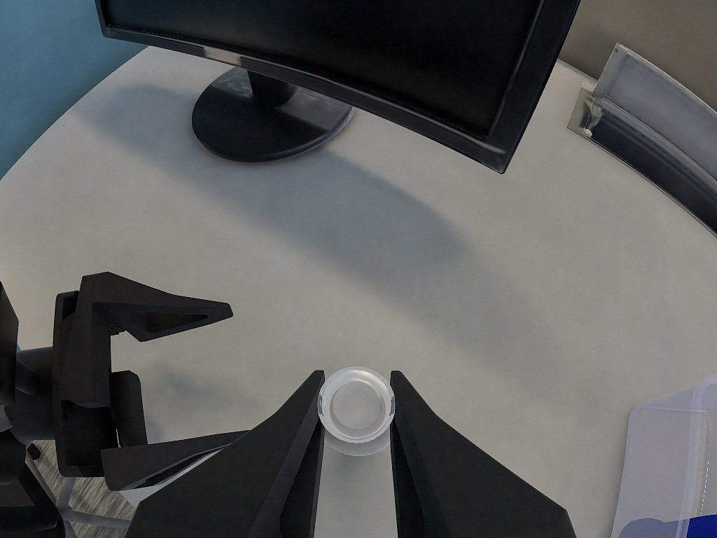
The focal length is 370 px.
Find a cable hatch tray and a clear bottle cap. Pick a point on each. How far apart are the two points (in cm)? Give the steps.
Cable hatch tray: at (651, 167), depth ≈ 48.4 cm
Clear bottle cap: at (368, 399), depth ≈ 9.4 cm
Gap across the image ≈ 55.6 cm
Depth gap = 48.4 - 9.4 = 39.0 cm
Distance = √(gap across the image² + depth gap²) = √(55.6² + 39.0²) = 67.9 cm
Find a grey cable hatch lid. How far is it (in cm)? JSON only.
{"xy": [651, 100], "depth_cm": 39.1}
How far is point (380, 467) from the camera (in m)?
0.246
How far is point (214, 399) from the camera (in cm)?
26.6
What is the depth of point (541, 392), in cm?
26.9
